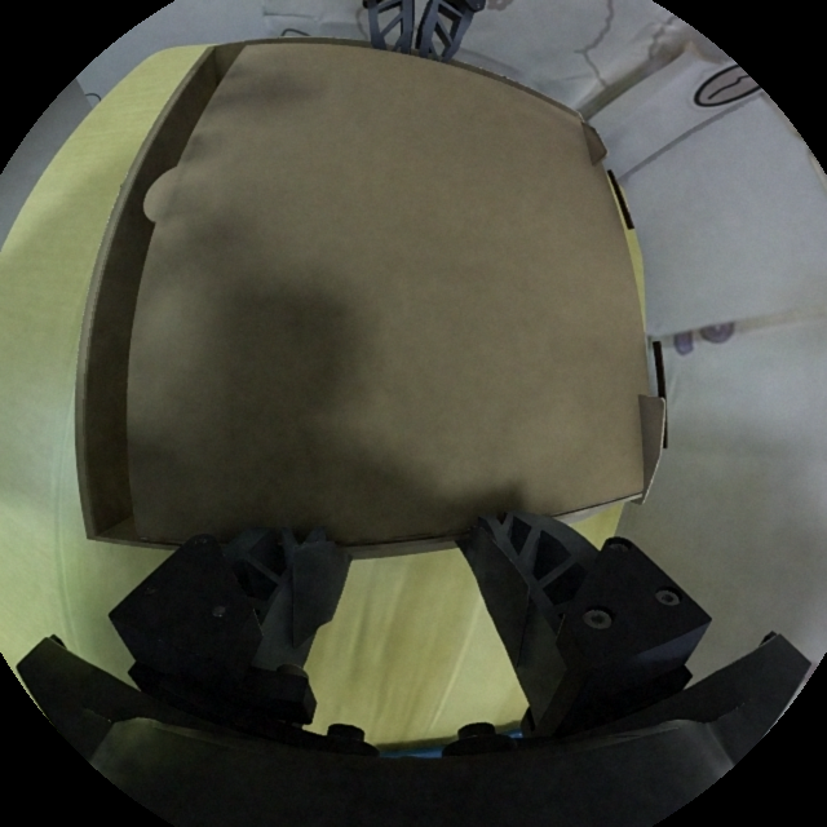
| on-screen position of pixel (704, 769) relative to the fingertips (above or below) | below |
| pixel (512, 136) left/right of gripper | right |
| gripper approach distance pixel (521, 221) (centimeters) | 0.8 |
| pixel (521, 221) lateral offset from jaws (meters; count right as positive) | 0.043 |
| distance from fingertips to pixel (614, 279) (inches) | 5.4 |
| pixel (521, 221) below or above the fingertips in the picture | above |
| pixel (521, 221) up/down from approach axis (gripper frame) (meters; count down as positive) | -0.114 |
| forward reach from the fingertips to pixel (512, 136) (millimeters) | 20 |
